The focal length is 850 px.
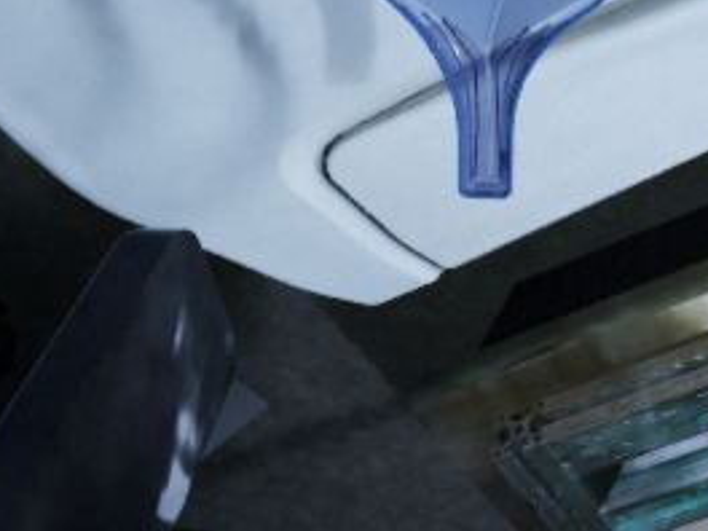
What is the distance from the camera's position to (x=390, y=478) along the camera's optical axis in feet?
6.467

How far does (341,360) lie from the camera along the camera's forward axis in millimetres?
1774

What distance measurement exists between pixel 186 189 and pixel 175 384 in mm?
270

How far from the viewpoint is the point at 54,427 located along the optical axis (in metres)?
0.080

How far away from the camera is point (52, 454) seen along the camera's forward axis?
0.078m

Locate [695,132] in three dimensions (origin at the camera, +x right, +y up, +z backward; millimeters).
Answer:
(149, 57, -350)

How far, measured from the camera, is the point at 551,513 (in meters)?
0.561

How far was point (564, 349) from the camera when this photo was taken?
0.522 meters

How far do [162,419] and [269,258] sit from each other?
321mm

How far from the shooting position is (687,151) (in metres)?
0.367

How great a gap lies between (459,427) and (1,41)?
1.198 feet

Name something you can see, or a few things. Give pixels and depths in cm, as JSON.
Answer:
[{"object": "washing machine", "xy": [607, 95], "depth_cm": 31.0}]

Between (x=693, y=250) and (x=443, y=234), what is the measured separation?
0.856 ft

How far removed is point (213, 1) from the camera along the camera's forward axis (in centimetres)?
29.4

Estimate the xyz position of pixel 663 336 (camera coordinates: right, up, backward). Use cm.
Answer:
(18.7, -4.6, -49.9)
